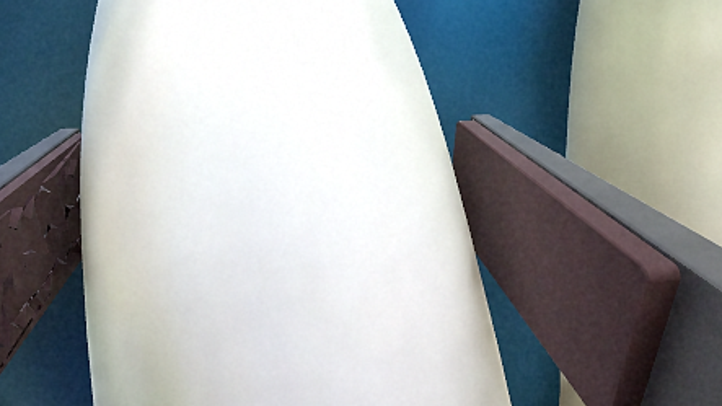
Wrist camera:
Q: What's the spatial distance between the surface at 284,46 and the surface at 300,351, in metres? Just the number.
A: 0.039
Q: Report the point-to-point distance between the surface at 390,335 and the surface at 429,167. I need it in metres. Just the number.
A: 0.025
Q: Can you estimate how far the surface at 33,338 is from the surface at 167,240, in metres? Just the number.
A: 0.068
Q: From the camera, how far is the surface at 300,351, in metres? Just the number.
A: 0.060
